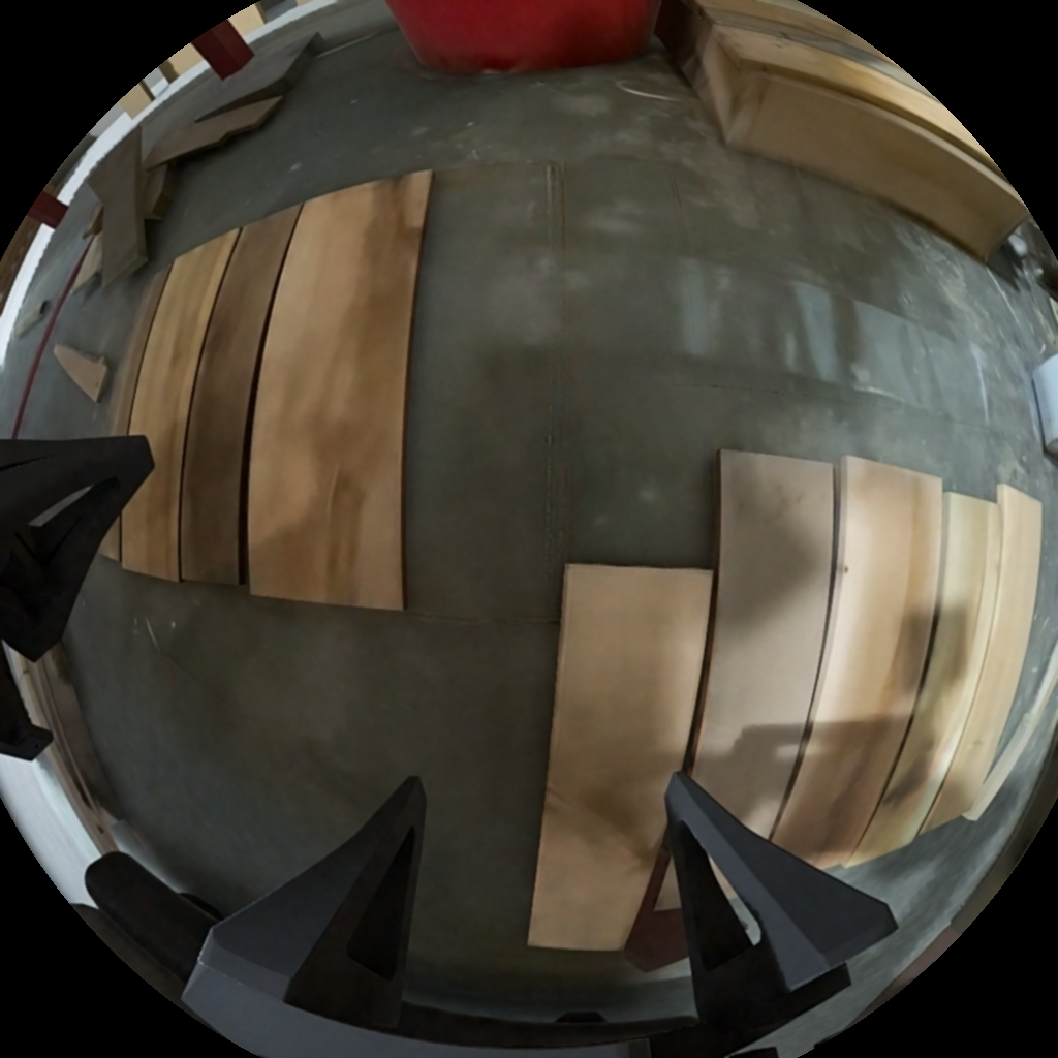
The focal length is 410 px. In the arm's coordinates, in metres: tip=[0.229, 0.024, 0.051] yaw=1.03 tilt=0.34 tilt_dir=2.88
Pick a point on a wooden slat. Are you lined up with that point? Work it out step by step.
Wooden slat: pixel (780, 659)
Spot straight below the gripper: (553, 731)
Error right in the picture ≈ 0.090 m
Error up in the picture ≈ 0.025 m
Picture right, in the arm's axes = (cos(yaw), sin(yaw)) = (cos(1.03), sin(1.03)) = (0.515, 0.857)
Picture up, in the arm's axes = (-sin(yaw), cos(yaw)) = (-0.857, 0.515)
Move = error right · picture right + error up · picture up = 0.090 · (0.515, 0.857) + 0.025 · (-0.857, 0.515) = (0.025, 0.090) m
New position = tip + move = (0.229, 0.024) + (0.025, 0.090) = (0.254, 0.114) m
Length of the move = √(0.025² + 0.090²) = 0.093 m
Lined up (within 0.02 m)? 0.093 ≥ 0.02, so no
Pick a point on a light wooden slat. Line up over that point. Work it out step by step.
Light wooden slat: pixel (611, 814)
Spot straight below the gripper: (553, 731)
Error right in the picture ≈ 0.025 m
Error up in the picture ≈ -0.042 m
Picture right, in the arm's axes = (cos(yaw), sin(yaw)) = (cos(1.03), sin(1.03)) = (0.515, 0.857)
Picture up, in the arm's axes = (-sin(yaw), cos(yaw)) = (-0.857, 0.515)
Move = error right · picture right + error up · picture up = 0.025 · (0.515, 0.857) + (-0.042) · (-0.857, 0.515) = (0.049, 0.000) m
New position = tip + move = (0.229, 0.024) + (0.049, 0.000) = (0.278, 0.024) m
Length of the move = √(0.049² + 0.000²) = 0.049 m
Lined up before the move (within 0.02 m)? 0.049 ≥ 0.02, so no
